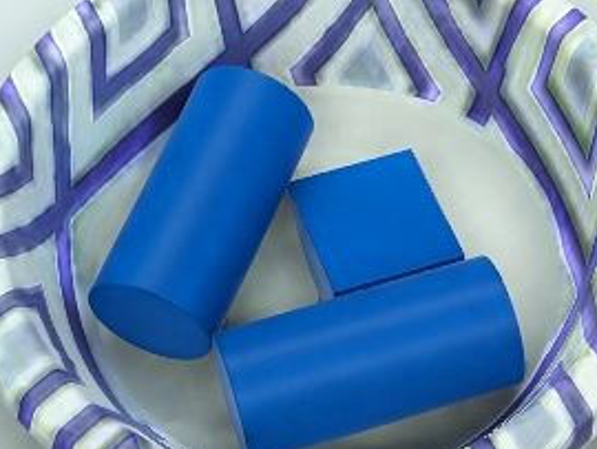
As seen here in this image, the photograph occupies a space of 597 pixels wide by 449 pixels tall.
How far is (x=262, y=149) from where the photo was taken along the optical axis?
451 mm

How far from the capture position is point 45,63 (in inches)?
17.87

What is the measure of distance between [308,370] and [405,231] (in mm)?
45

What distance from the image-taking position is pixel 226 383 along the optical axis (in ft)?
1.409

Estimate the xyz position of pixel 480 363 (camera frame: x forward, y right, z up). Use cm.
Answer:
(42.7, 3.7, -2.9)

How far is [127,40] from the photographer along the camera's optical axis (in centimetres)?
46.4

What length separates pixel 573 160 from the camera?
17.95 inches

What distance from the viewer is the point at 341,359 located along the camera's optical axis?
0.422 meters

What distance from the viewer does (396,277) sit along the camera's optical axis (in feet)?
1.447

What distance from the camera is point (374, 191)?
45.9cm

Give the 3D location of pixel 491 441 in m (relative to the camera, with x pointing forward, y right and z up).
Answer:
(0.401, 0.037, -0.042)
